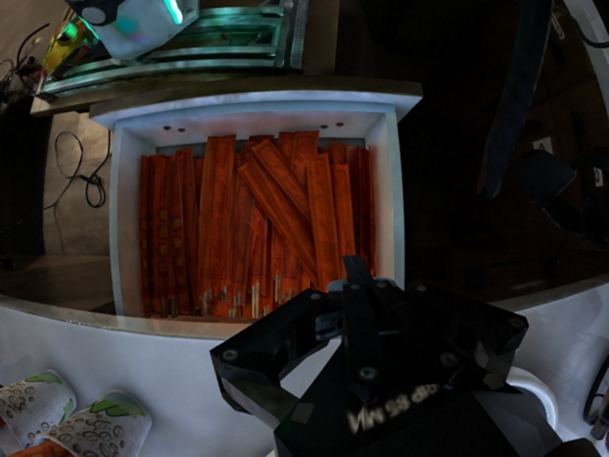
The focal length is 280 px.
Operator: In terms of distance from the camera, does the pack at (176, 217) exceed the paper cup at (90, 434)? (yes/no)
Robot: yes
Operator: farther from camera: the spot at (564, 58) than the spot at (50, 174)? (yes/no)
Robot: no
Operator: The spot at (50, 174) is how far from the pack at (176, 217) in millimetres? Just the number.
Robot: 1396
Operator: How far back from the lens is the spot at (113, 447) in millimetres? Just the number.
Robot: 146
